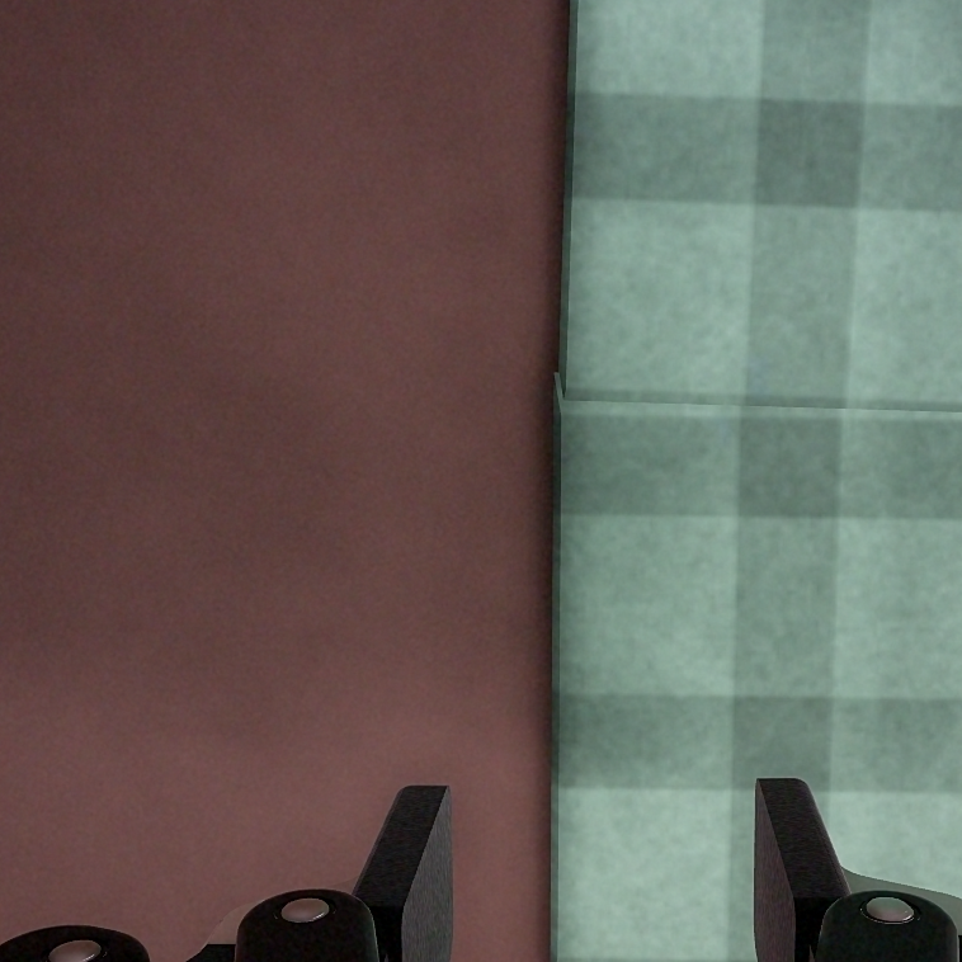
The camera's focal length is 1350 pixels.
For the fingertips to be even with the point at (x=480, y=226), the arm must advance 3 cm.
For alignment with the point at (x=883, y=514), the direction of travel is right.
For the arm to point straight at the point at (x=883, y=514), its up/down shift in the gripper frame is 4 cm up.
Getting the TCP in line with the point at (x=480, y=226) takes 2 cm left and 8 cm up.
